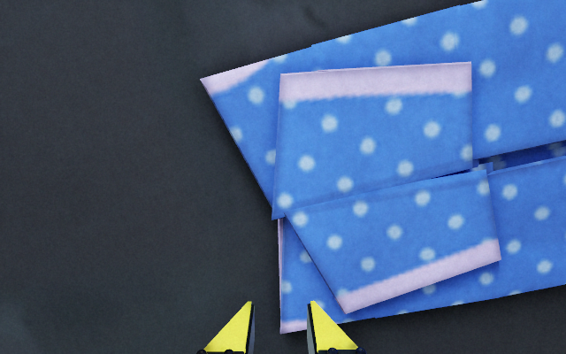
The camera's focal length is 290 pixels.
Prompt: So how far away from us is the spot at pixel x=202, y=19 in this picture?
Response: about 16.2cm

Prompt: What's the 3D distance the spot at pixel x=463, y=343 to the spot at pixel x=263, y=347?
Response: about 14.1cm

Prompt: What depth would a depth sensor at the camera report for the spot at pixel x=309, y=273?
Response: about 18.2cm

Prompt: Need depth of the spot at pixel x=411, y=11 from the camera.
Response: about 16.1cm

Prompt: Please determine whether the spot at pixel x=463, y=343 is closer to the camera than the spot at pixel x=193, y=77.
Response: no

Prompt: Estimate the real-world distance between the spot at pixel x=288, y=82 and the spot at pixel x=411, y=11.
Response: about 8.1cm

